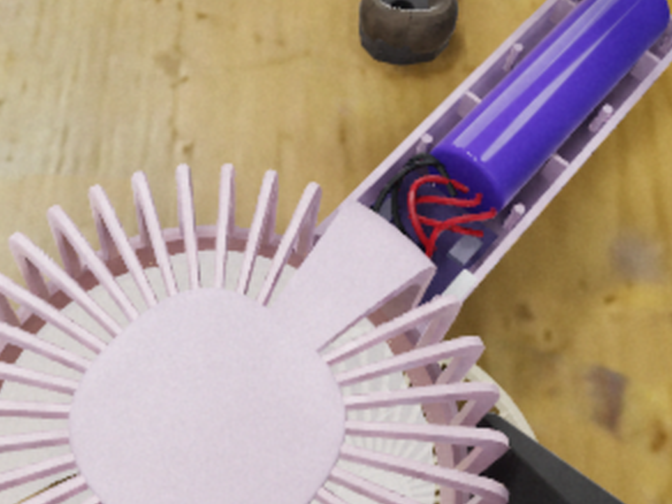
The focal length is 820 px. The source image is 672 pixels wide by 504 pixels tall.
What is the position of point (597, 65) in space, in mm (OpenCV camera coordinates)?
(42, -30, 135)

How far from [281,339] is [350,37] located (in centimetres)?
11.0

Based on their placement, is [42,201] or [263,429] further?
[42,201]

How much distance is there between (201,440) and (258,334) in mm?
13

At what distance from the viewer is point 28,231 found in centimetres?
15.6

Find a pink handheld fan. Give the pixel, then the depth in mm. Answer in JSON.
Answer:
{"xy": [224, 380], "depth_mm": 90}

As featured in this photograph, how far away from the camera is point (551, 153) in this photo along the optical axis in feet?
0.436

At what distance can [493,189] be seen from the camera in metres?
0.126

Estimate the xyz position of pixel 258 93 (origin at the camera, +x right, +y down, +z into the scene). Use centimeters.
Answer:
(-1.7, -3.4, 17.6)

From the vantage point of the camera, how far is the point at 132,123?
169 mm

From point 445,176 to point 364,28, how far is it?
0.202 feet

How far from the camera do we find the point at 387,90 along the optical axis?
7.12 inches

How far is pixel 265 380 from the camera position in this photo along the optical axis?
91 millimetres

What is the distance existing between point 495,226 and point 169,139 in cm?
7.1

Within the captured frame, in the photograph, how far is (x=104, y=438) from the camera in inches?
3.38

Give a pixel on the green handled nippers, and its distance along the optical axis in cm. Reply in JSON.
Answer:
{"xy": [422, 31], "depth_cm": 17.3}

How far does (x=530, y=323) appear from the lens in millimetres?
162

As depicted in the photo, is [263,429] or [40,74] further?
[40,74]
